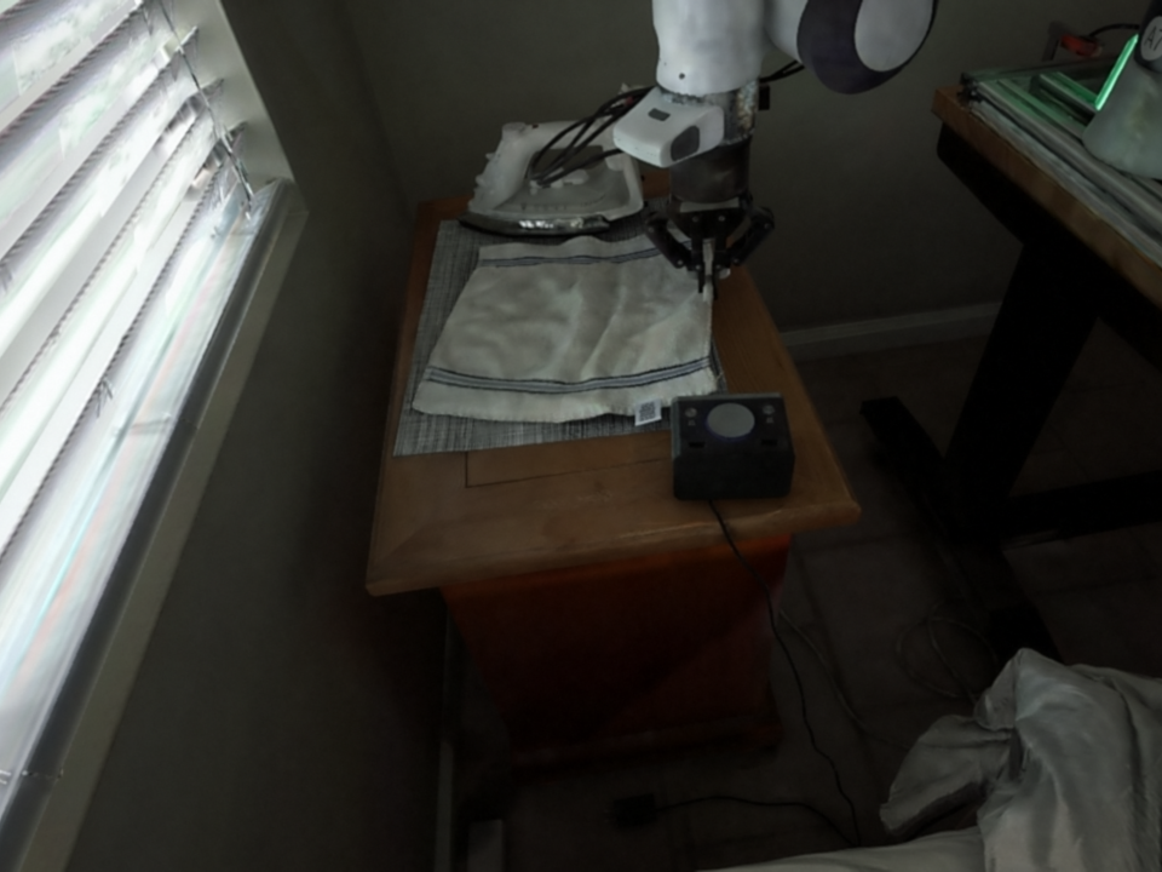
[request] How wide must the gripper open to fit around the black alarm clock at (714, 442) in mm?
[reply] about 98 mm
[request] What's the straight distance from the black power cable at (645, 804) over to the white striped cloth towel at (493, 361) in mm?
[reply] about 661 mm
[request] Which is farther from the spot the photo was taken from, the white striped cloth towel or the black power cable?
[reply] the black power cable
